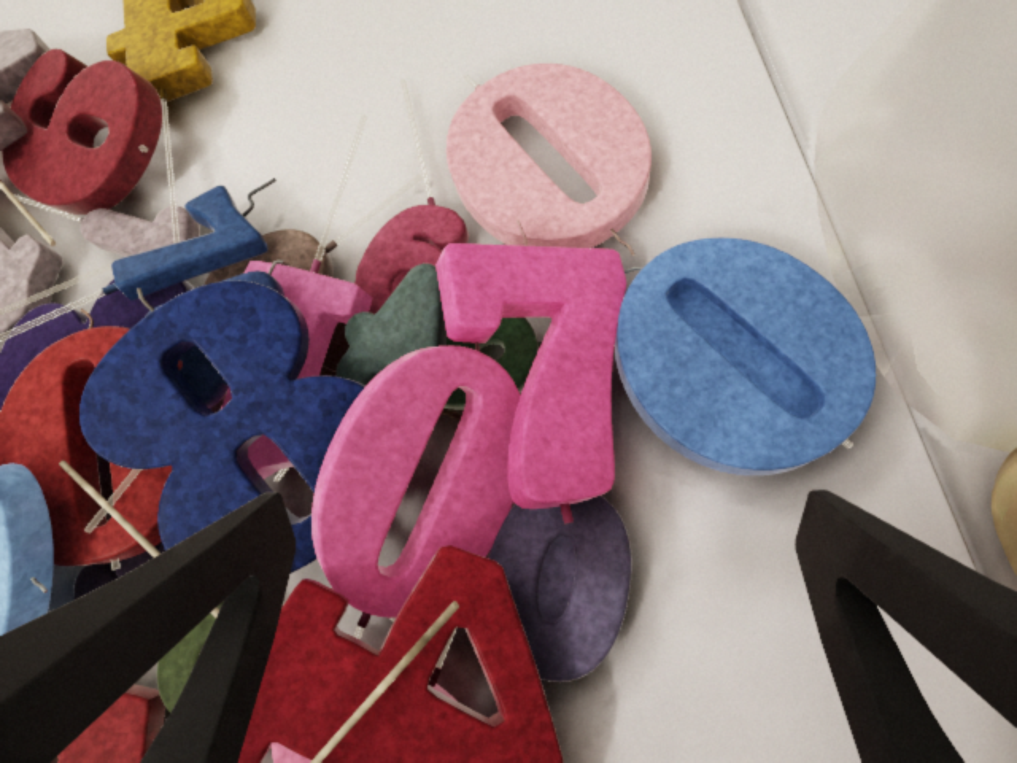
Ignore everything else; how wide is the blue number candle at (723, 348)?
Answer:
roughly 7.0 cm
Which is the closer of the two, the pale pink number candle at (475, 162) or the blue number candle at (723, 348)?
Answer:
the blue number candle
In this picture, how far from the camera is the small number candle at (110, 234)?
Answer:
roughly 22.1 cm
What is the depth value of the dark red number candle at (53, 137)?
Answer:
roughly 22.9 cm
